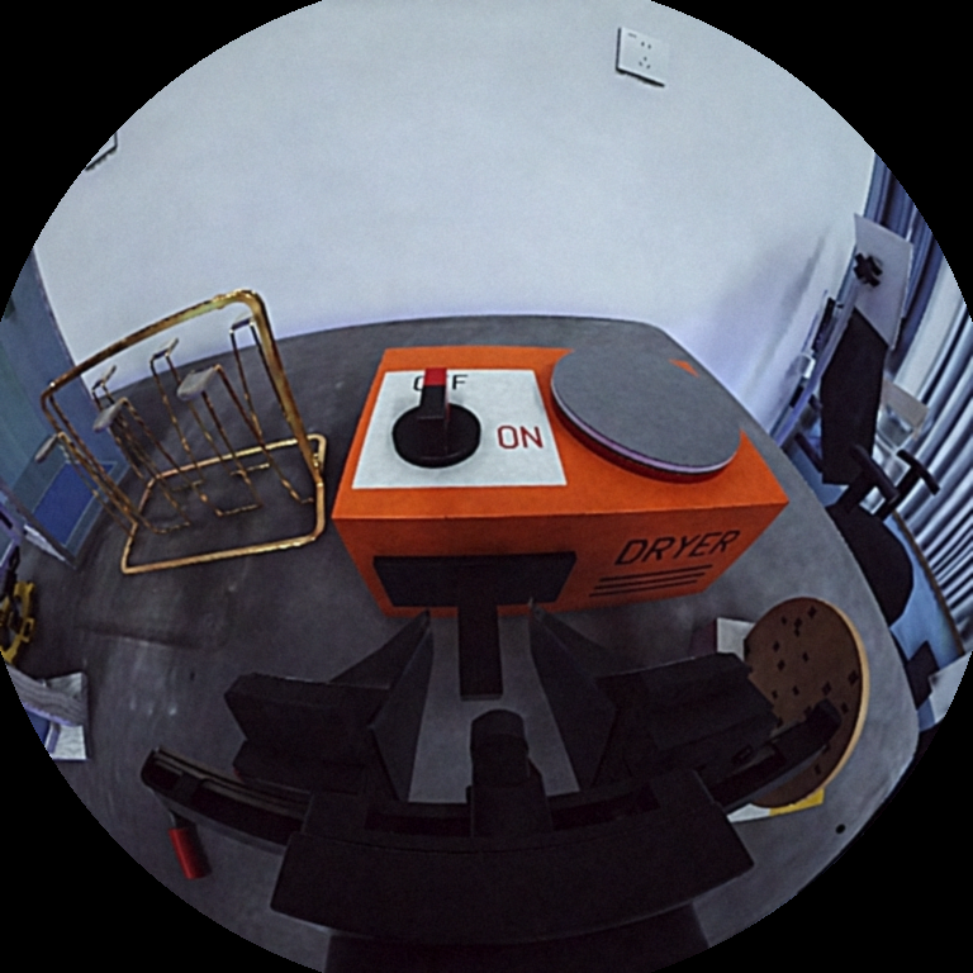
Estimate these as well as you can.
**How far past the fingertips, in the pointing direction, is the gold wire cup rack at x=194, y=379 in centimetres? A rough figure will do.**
About 4 cm.

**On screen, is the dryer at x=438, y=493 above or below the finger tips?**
The dryer at x=438, y=493 appears above the finger tips in the photo.

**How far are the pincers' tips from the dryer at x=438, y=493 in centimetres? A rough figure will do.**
Approximately 5 cm.

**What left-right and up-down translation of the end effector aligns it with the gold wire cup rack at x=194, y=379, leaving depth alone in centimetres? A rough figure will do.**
You'd go 15 cm left and 10 cm up.

